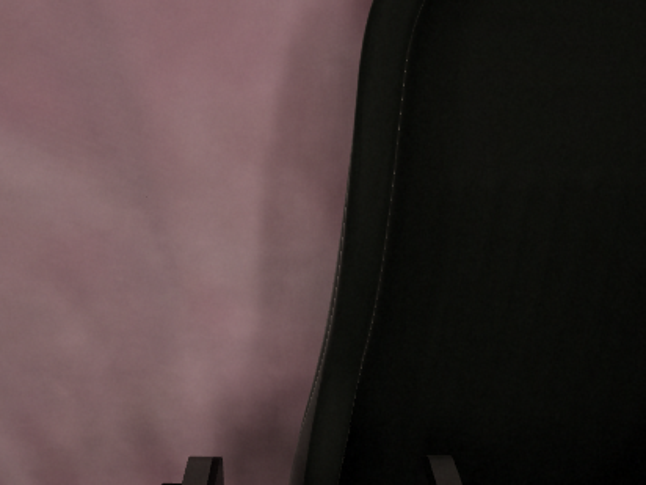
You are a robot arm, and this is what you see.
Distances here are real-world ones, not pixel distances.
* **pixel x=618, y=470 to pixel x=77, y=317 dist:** 13.9 centimetres
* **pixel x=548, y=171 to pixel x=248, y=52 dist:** 6.6 centimetres
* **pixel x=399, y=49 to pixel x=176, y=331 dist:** 9.1 centimetres
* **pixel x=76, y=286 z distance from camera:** 15.5 centimetres
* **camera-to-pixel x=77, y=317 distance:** 15.9 centimetres
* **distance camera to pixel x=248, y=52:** 13.0 centimetres
